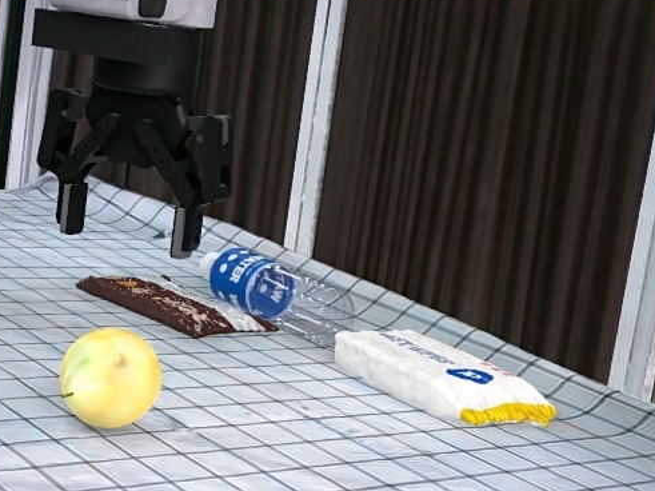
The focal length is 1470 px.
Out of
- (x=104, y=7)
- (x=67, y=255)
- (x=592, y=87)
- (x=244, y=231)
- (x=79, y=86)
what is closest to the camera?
(x=104, y=7)

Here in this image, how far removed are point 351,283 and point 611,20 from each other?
0.404 metres

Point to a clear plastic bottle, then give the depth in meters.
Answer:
(242,275), 1.493 meters

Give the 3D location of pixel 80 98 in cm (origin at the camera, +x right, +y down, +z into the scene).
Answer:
(-17.8, -10.6, 106.1)

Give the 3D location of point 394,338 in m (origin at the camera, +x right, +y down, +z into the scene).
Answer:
(0.062, 0.087, 1.379)

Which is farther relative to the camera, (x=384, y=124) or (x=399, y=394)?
(x=384, y=124)

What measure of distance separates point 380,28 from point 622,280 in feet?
1.455

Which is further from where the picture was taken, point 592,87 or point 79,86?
point 79,86

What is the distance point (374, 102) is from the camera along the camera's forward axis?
5.584 ft

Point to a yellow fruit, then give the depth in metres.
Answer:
(130, 379), 1.054 metres

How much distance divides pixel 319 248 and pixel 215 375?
0.527m

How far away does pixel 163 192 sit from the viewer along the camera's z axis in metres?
1.957

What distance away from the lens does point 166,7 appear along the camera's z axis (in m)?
0.985

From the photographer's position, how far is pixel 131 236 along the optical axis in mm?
1847

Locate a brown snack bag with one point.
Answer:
[162, 308]

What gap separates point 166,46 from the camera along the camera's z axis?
3.190 feet

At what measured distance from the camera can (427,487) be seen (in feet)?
3.466

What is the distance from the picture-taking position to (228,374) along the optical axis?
127.9 centimetres

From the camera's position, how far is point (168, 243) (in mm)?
1831

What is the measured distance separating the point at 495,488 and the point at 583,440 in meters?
0.182
